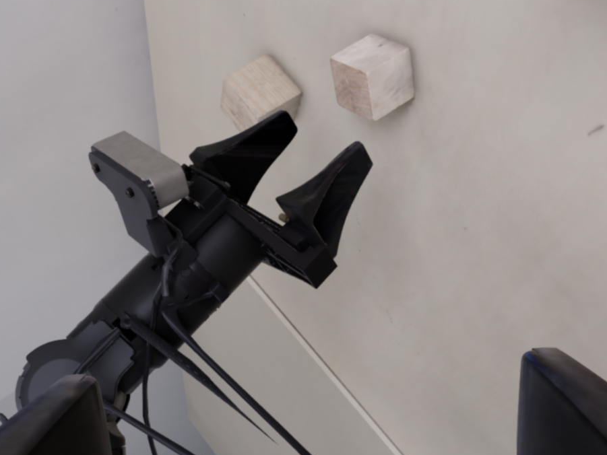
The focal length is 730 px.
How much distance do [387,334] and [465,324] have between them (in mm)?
154

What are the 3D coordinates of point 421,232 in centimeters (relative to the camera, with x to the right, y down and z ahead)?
(9.8, 0.4, 60.7)

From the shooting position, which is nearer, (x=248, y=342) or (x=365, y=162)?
(x=365, y=162)

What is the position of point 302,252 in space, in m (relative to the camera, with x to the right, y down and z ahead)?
(-0.001, 0.015, 0.439)

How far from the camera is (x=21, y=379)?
42.9cm

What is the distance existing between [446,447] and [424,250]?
30.2 cm

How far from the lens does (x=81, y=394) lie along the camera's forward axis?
113 millimetres

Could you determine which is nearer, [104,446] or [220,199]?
[104,446]

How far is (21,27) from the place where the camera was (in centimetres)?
72.5

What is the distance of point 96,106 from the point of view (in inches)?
35.01

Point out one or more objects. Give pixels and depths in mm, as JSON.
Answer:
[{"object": "wooden cube", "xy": [364, 86], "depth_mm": 484}]

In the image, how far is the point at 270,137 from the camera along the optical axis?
52.3cm

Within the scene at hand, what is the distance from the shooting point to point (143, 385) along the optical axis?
444 millimetres

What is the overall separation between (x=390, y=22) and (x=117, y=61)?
45.7cm

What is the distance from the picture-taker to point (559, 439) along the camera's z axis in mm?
104

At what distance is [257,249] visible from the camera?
464 mm

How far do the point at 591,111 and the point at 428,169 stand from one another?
165 mm

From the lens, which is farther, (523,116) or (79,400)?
(523,116)
